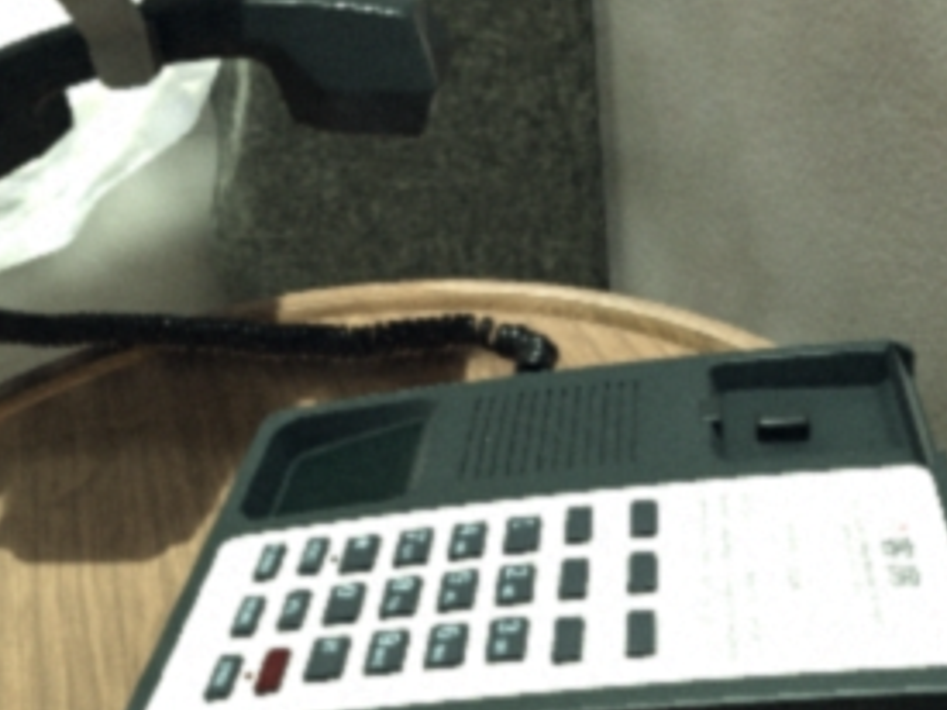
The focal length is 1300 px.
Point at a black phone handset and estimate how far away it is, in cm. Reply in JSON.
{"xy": [356, 60], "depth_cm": 42.6}
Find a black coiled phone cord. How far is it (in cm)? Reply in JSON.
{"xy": [56, 329], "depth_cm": 51.1}
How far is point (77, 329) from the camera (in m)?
0.51
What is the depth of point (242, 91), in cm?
78.4
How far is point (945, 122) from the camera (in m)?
0.47
